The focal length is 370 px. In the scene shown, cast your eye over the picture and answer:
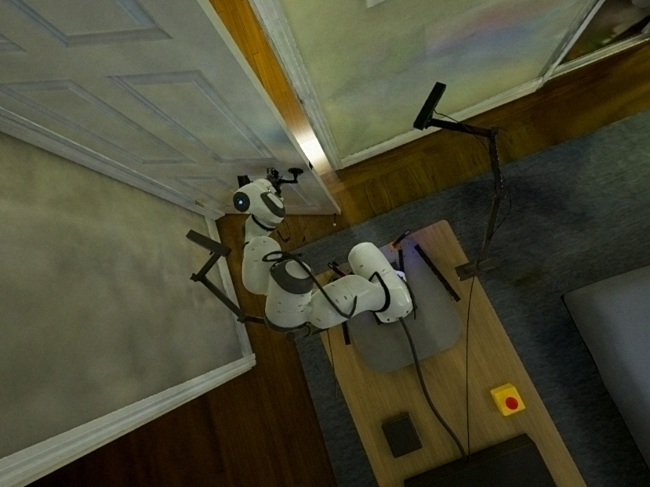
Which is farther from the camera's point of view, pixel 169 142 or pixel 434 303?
pixel 434 303

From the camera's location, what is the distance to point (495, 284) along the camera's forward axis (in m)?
2.164

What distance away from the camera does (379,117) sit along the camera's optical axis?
1.933 metres

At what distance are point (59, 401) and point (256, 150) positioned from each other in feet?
3.115

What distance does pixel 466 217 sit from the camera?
2242 millimetres

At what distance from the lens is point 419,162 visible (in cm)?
234.4

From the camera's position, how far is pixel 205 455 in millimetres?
2353

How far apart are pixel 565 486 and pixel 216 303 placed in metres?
1.743

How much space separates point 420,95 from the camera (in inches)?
72.94

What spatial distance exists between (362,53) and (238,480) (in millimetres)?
2417

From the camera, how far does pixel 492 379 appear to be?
1.425 m

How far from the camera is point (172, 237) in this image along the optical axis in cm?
193.7

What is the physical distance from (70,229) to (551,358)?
2368 millimetres

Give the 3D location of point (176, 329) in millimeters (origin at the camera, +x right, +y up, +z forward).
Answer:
(-668, -378, 1696)

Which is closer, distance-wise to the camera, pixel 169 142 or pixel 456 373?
pixel 169 142

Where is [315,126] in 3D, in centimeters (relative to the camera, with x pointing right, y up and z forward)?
(-4.7, 58.6, 178.5)

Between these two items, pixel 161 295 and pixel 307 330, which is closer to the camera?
pixel 307 330
